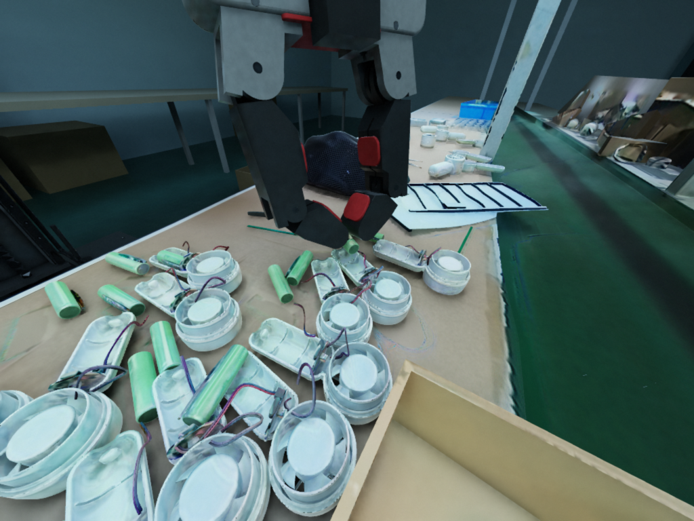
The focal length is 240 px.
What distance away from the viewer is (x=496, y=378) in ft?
0.61

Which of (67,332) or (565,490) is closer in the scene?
(565,490)

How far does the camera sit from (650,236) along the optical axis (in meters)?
0.46

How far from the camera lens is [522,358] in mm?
243

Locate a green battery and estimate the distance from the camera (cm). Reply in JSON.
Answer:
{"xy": [62, 300], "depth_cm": 21.0}

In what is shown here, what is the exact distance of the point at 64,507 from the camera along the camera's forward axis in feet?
0.40

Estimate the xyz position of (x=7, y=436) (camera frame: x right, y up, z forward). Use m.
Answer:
(-0.180, -0.093, 0.126)

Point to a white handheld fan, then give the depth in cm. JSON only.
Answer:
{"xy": [74, 432], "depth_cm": 12.2}

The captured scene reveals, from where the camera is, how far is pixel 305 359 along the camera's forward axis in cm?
18.3

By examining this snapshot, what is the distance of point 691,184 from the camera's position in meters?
0.55

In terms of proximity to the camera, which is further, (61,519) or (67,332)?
(67,332)

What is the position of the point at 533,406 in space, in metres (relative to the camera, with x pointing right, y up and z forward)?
(0.162, -0.127, 0.207)

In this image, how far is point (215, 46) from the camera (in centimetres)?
16.1

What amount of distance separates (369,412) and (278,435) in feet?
0.18

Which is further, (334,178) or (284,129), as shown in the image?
(334,178)

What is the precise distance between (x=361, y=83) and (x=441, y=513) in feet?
1.04

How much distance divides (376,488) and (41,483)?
0.17 m

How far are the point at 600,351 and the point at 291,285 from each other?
339 mm

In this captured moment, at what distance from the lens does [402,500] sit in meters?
0.13
